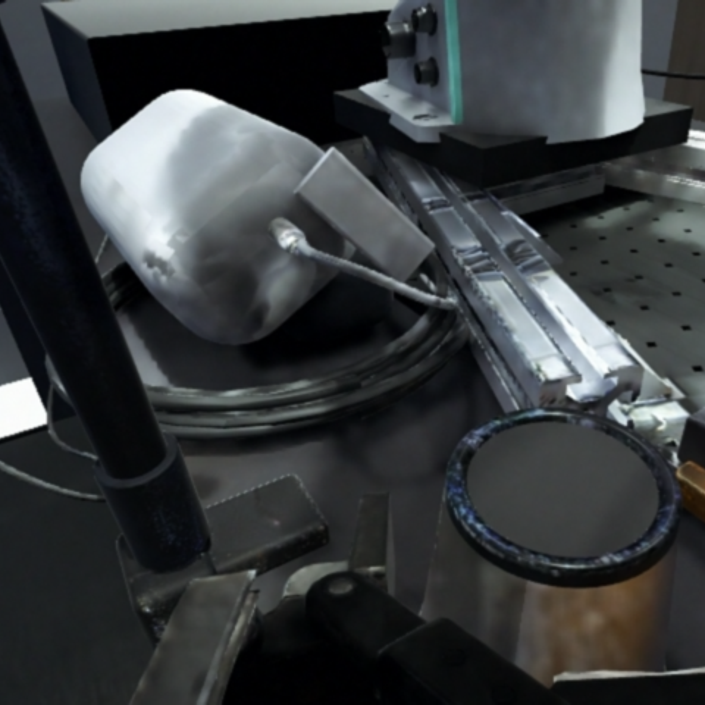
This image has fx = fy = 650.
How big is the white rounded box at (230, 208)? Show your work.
True size ~ 16.1 cm
Endpoints: (134, 116), (356, 330)
Size in pixels = sqrt((356 - 134)**2 + (330 - 116)**2) = 308 px
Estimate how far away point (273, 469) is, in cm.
25.7
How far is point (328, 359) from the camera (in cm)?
32.2
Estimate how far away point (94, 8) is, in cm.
71.7
